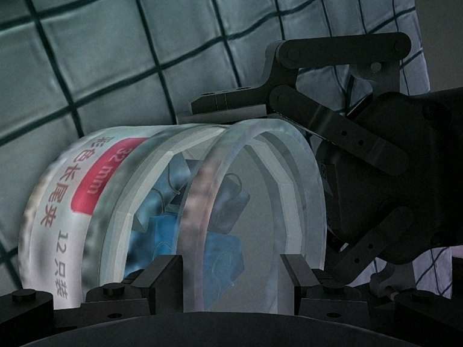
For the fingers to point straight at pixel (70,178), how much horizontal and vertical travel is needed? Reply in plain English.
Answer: Needs 56 mm left and 31 mm up to point at pixel (70,178).
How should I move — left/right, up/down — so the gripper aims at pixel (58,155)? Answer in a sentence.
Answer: Slide 65 mm left and 38 mm up.
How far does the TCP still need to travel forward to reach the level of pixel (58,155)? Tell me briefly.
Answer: 50 mm forward.
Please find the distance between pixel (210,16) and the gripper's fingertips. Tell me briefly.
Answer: Estimated at 152 mm.
